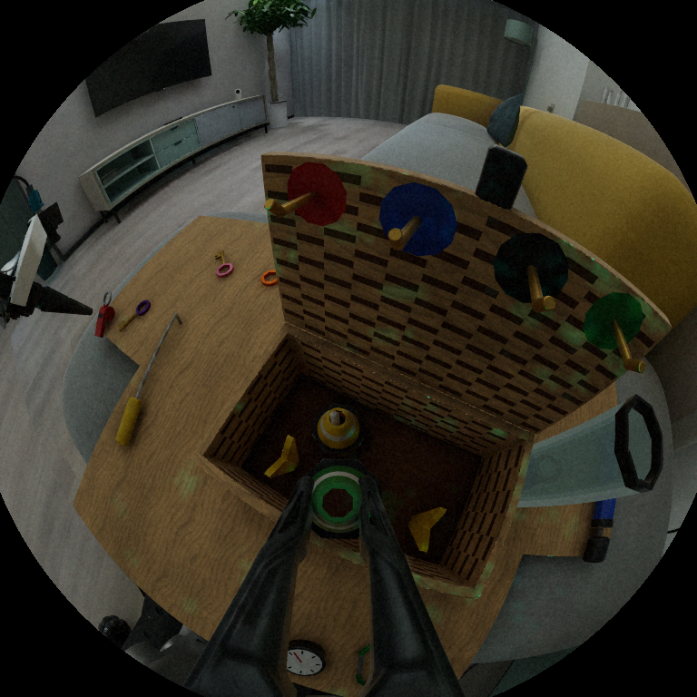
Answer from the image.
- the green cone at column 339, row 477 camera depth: 3.0in
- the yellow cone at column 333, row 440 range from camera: 5.9in
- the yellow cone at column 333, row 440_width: 1.3in
